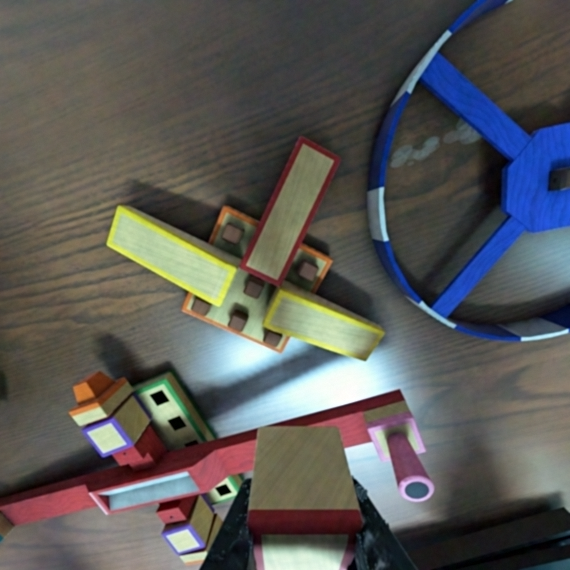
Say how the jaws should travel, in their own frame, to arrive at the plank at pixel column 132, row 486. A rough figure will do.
0.14 metres left, 0.14 metres down and 0.10 metres forward
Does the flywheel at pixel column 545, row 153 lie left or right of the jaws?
right
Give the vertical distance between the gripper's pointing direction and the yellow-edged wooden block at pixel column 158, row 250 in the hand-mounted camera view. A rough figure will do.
0.07 metres up
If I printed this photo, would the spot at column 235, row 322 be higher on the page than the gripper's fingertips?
yes
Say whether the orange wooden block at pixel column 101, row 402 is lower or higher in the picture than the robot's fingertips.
higher
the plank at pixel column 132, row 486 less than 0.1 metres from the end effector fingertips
no
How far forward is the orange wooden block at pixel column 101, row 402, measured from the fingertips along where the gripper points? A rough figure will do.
0.10 metres
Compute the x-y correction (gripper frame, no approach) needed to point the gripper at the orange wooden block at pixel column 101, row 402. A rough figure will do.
0.15 metres left and 0.05 metres down
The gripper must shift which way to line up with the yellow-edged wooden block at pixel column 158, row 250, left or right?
left
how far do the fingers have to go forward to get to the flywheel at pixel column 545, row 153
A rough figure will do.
0.12 metres
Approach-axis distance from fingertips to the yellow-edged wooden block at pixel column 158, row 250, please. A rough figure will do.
0.11 metres
